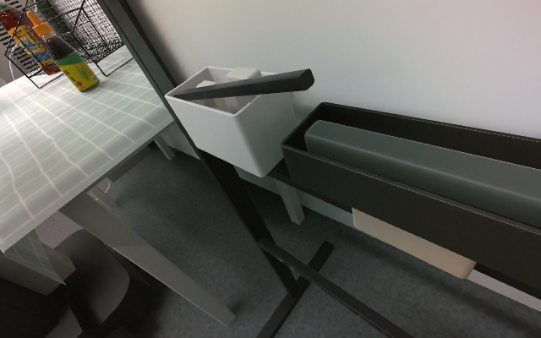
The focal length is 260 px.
I want to know how far the small dark seasoning bottle @ (70, 63) is from the camera.
[A] 59.7cm
[B] 97.1cm
-> A
Quick sanity check: the spot at pixel (106, 314) more than 60cm out from the camera?
[A] No
[B] Yes
-> B
Measure how far the black wire rack @ (106, 55) and the spot at pixel (399, 217) are from each other.
[A] 24.7cm
[B] 13.5cm
[C] 82.9cm
[D] 45.2cm
-> C
what depth is the black wire rack @ (106, 55) at
[A] 69.3cm
[B] 15.1cm
[C] 25.0cm
[D] 41.7cm
-> A
The spot at pixel (139, 256) closer than 93cm to the lens?
[A] Yes
[B] No
-> A
So is the spot at pixel (488, 243) further from the camera than 20cm, would you say?
[A] Yes
[B] No
-> B
Find the distance between the spot at pixel (535, 212) and the camera.
[A] 14.3cm
[B] 9.4cm
-> B
farther from camera: the spot at pixel (343, 250) than the spot at pixel (399, 217)?
[A] No
[B] Yes
-> B
